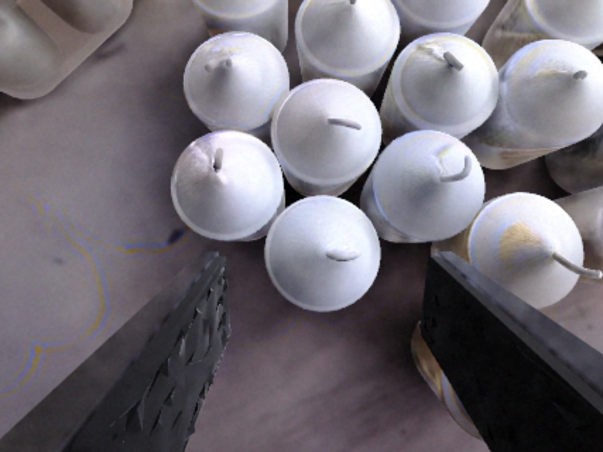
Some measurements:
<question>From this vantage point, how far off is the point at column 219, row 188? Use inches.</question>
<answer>3.8 in</answer>
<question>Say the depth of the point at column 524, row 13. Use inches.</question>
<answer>4.6 in</answer>
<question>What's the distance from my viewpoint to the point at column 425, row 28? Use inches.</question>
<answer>4.5 in</answer>
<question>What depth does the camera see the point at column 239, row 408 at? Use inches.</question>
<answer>5.4 in</answer>
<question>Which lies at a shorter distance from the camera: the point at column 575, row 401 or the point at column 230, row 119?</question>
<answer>The point at column 575, row 401</answer>
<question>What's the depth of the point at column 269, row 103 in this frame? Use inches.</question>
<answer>4.4 in</answer>
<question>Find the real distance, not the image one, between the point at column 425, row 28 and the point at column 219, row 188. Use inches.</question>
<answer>3.7 in</answer>
